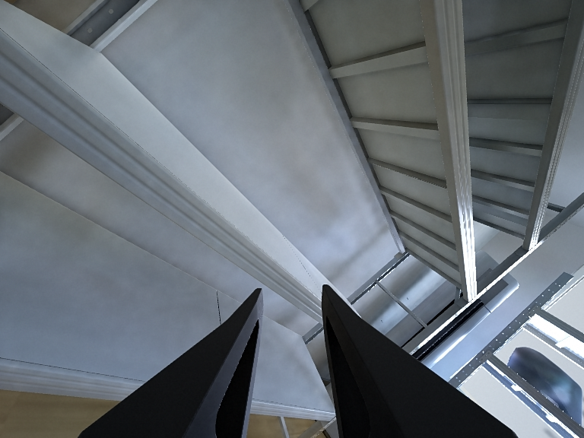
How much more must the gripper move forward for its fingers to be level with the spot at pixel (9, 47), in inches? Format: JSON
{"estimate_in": 5.3}
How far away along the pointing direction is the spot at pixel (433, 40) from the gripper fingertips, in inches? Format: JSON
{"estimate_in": 12.9}
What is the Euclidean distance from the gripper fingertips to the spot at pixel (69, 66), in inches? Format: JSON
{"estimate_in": 14.4}
